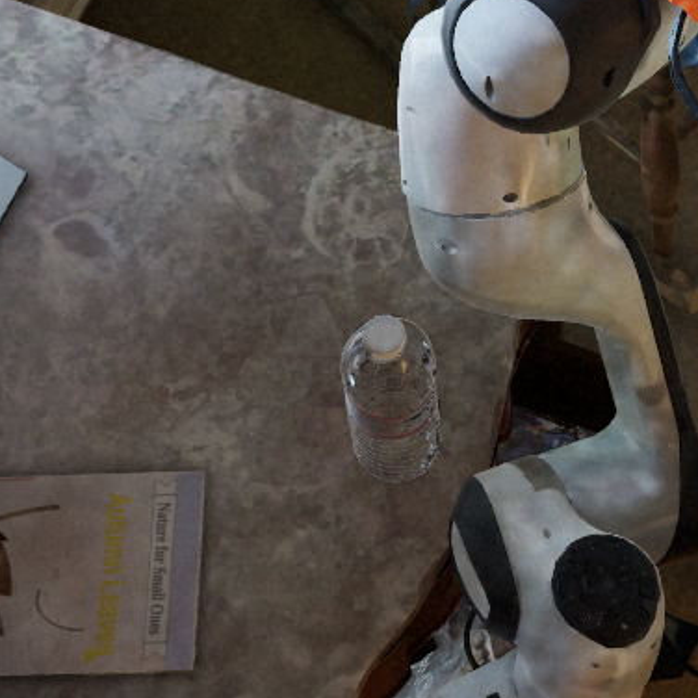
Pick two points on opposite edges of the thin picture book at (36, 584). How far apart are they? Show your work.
Physical size: about 14.9 cm
Edges: (33, 475), (40, 675)
Apparent size = sqrt((40 - 33)^2 + (675 - 475)^2) = 200 px
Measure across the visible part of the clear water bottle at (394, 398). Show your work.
Physical size: about 6.1 cm
Edges: (347, 406), (435, 392)
Apparent size = sqrt((435 - 347)^2 + (406 - 392)^2) = 89 px
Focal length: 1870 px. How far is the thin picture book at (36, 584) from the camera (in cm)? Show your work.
Depth = focal length * physical size / apparent size = 1870 * 14.9 / 200 = 139.3 cm
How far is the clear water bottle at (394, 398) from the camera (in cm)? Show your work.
Depth = focal length * physical size / apparent size = 1870 * 6.1 / 89 = 128.2 cm
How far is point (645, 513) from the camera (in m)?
1.230
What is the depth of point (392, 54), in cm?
215.5
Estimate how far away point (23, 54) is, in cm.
154.4
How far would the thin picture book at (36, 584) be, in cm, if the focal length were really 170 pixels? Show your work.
Depth = focal length * physical size / apparent size = 170 * 14.9 / 200 = 12.7 cm
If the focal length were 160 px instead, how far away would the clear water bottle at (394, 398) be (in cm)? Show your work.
Depth = focal length * physical size / apparent size = 160 * 6.1 / 89 = 11.0 cm
